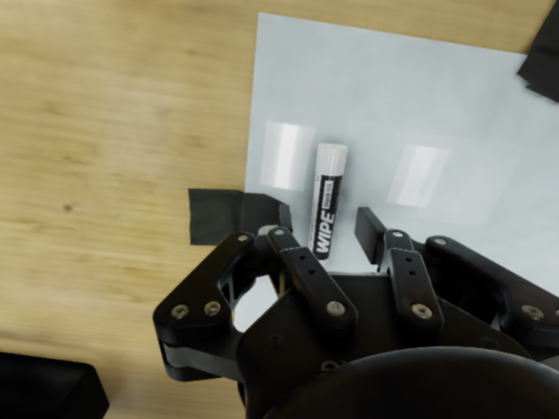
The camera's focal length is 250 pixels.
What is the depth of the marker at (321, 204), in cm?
17.3
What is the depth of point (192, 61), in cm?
14.9
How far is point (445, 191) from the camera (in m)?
0.177
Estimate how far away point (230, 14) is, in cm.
14.0
